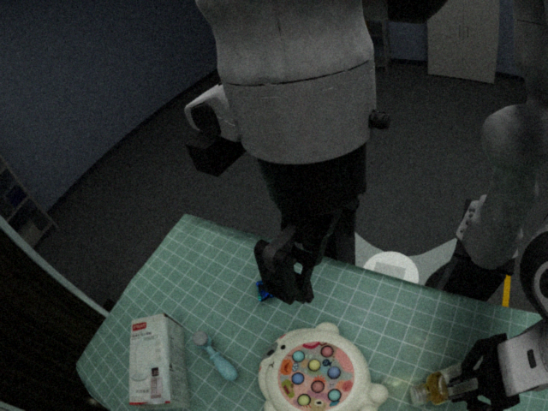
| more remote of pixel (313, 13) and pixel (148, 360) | Pixel (148, 360). |
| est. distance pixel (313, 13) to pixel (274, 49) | 2.3 centimetres. |
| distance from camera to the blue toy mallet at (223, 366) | 49.8 centimetres. |
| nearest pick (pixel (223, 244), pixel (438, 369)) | Pixel (438, 369). |
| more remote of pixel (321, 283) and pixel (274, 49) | Pixel (321, 283). |
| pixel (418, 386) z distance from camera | 37.6 centimetres. |
